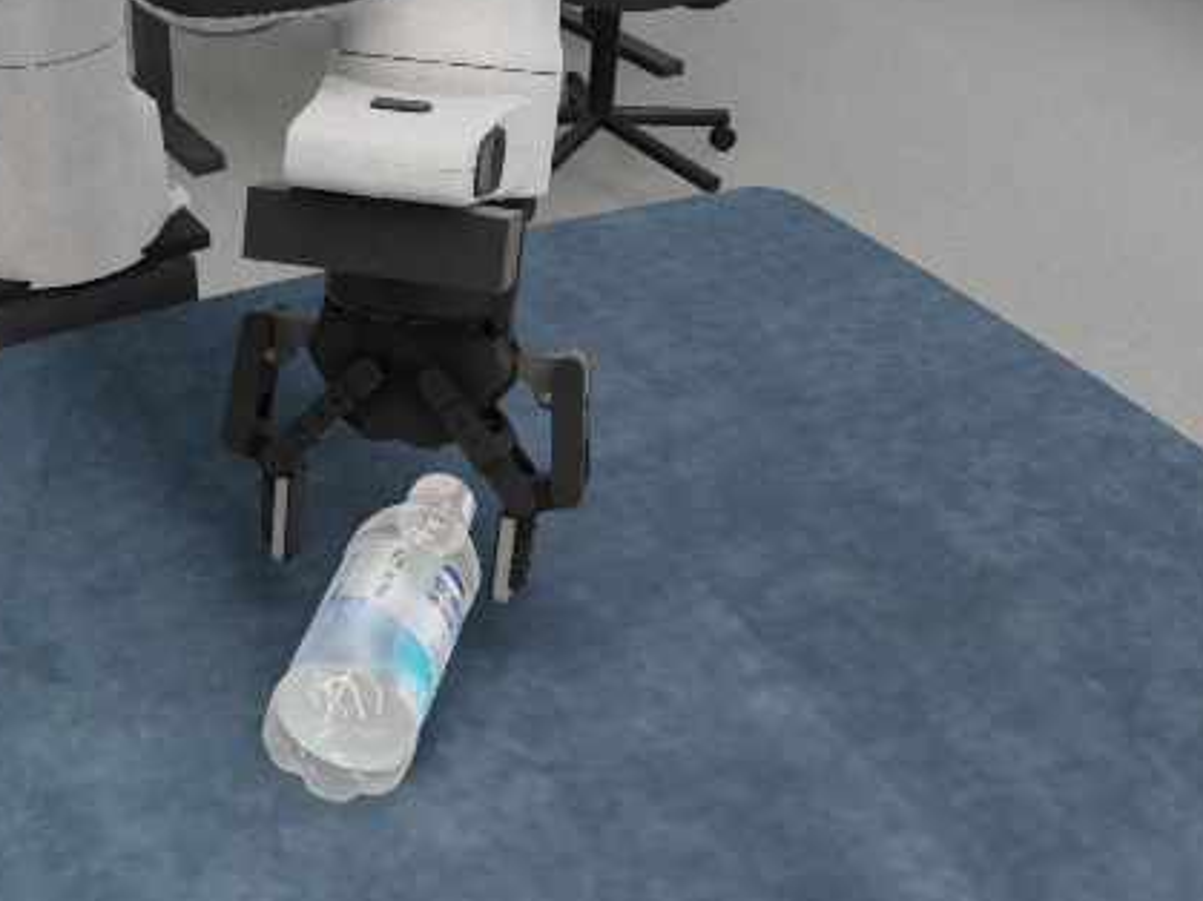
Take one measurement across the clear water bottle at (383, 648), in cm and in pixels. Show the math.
Physical span ≈ 5.4 cm
Opposite edges: (316, 615), (440, 676)
Span in pixels = sqrt((440 - 316)^2 + (676 - 615)^2) = 138 px
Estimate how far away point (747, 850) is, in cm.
51.9
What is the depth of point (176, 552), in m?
0.640
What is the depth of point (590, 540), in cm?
66.1
